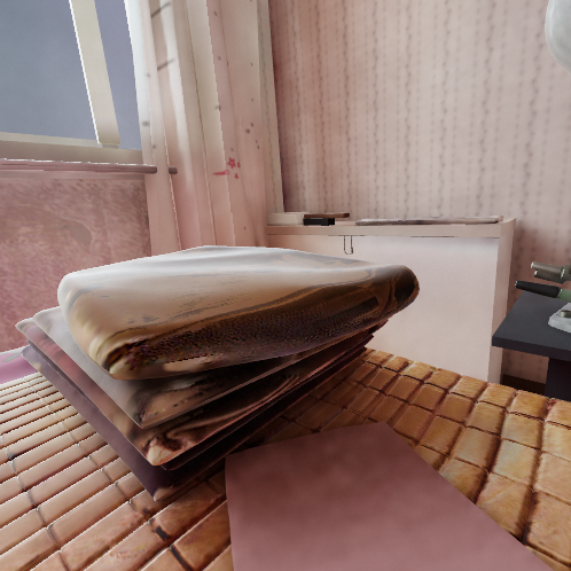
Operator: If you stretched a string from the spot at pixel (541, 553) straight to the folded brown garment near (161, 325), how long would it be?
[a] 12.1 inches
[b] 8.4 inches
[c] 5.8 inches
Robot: b
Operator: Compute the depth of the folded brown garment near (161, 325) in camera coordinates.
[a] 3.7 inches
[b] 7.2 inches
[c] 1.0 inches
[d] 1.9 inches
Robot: b
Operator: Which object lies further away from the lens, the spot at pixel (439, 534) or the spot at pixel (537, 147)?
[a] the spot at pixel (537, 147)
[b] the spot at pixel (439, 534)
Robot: a
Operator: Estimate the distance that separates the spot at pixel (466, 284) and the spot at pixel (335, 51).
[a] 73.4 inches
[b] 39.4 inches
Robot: b
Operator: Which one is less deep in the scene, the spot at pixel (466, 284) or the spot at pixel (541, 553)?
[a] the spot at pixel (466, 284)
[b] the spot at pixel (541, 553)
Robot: b
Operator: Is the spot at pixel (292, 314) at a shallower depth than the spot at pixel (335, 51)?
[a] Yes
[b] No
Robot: a
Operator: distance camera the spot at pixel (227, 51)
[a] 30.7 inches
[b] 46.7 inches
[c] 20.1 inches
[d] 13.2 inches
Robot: b
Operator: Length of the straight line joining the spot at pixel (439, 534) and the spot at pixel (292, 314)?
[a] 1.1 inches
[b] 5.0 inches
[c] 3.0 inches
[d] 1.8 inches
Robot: b
